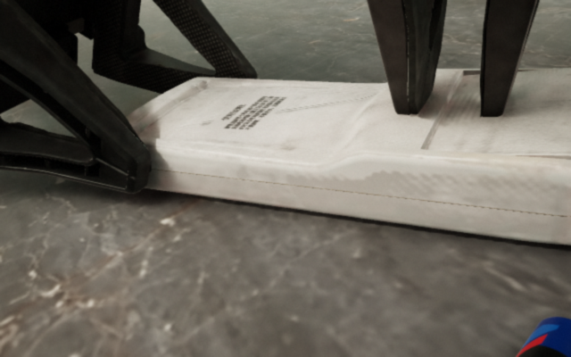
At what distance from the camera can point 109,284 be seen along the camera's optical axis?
0.119 m

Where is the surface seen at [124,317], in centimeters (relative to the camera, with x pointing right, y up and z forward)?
(-3.4, -2.9, 10.8)

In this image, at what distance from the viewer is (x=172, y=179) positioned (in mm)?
145

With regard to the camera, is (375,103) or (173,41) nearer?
(375,103)

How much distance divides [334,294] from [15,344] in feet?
0.222

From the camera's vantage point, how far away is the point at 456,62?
20.3cm

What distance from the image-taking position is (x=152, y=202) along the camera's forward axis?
14.9 cm

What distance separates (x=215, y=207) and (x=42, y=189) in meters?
0.069

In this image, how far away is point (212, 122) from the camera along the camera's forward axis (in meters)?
0.151

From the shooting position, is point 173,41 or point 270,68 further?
point 173,41

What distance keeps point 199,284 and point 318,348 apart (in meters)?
0.034

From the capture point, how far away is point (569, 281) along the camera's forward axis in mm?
95

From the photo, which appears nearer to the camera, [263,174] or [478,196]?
[478,196]

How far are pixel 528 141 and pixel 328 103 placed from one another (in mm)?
61

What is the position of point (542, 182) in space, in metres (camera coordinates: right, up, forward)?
(0.048, -0.001, 0.096)

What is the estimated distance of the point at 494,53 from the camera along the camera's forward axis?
0.101 metres

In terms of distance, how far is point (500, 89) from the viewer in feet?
0.352
